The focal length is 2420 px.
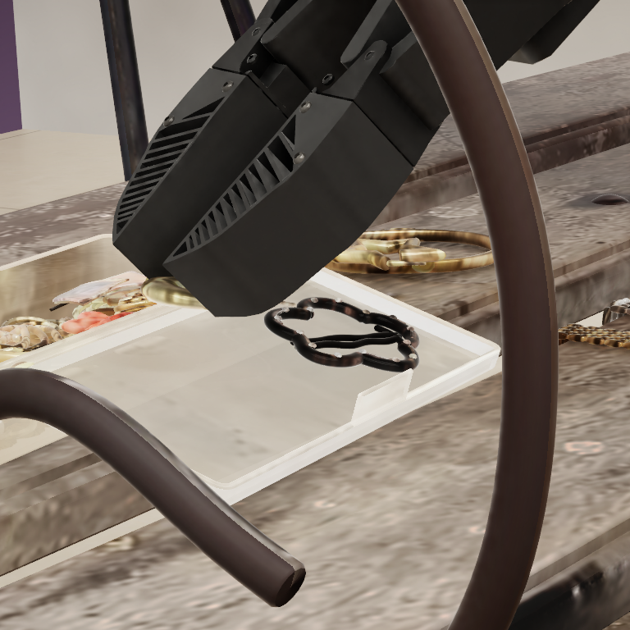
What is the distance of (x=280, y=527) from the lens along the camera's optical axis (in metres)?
0.578

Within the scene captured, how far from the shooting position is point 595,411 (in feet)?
2.204

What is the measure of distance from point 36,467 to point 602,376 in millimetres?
177

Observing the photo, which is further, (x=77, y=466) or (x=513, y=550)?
(x=77, y=466)

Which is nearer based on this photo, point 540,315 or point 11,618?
point 540,315

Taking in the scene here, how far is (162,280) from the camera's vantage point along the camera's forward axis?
0.655 m

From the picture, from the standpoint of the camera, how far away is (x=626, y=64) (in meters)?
1.329

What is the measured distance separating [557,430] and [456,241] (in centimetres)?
23.5

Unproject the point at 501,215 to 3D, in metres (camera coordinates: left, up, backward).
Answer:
(-0.030, 0.016, -0.383)

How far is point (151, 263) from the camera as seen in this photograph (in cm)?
66.5

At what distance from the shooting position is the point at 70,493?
2.059ft

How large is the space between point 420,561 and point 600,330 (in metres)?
0.211

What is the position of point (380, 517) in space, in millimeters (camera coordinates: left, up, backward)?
(-16, -49, -585)

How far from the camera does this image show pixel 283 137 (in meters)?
0.638

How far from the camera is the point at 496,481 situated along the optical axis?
400mm

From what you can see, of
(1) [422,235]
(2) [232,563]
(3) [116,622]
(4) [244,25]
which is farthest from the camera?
(4) [244,25]
